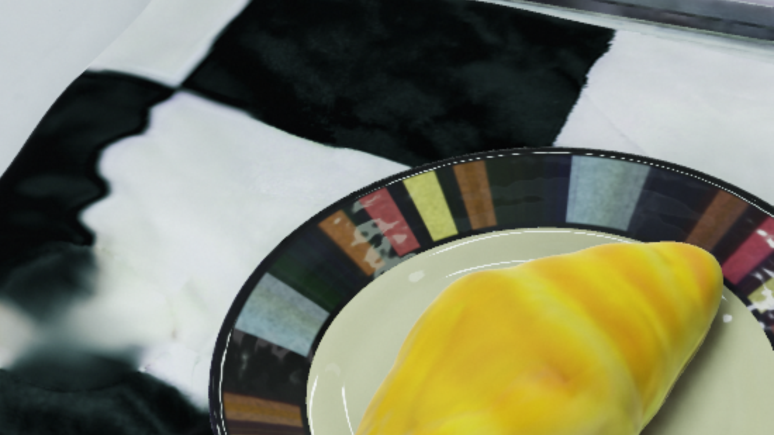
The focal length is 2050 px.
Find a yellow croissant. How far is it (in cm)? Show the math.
Pixel: (473, 365)
Edges: (364, 412), (703, 340)
Size in pixels = √((703 - 364)² + (412 - 340)²) = 347 px
Physical size ≈ 12.1 cm
Depth = focal length · physical size / size in pixels = 2050 · 12.1 / 347 = 71.5 cm
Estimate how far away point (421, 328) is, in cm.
67.6
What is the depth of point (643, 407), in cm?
66.7
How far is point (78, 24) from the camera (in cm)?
92.6
